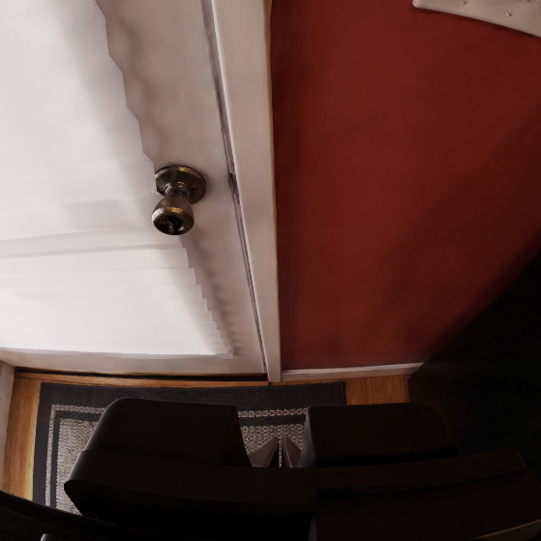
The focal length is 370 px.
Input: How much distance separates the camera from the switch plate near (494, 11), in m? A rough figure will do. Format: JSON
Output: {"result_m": 0.21}
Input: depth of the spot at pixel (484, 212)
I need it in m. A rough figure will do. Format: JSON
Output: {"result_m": 0.45}
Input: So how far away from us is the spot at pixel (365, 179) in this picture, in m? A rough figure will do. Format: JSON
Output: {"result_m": 0.41}
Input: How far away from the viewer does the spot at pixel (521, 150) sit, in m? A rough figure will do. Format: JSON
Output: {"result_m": 0.35}
